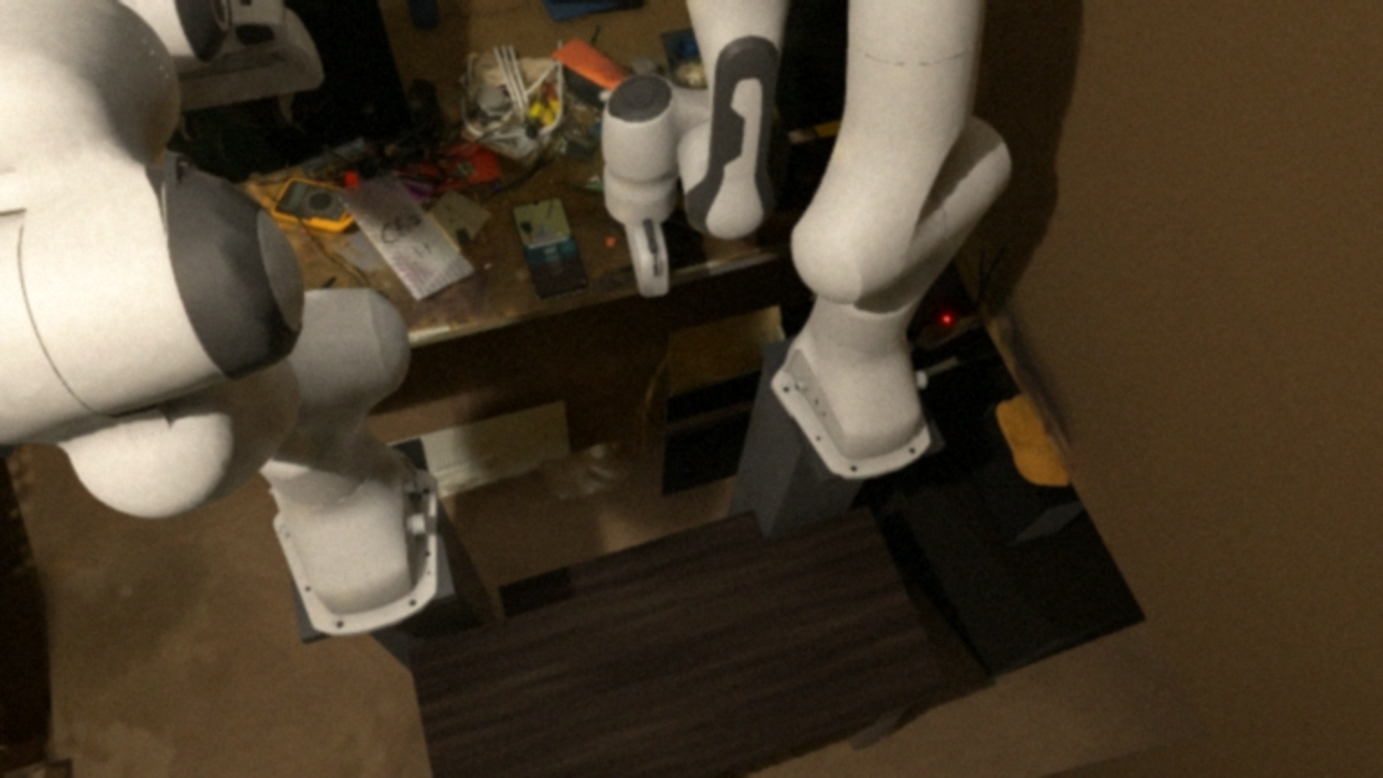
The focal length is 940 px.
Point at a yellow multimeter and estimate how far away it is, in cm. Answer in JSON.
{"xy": [303, 195], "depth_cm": 128.0}
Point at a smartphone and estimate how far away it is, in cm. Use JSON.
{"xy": [560, 253], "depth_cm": 129.1}
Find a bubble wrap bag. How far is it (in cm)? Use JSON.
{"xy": [434, 263], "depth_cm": 126.2}
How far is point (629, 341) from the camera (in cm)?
207.6
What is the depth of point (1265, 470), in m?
0.94
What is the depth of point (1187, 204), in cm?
94.4
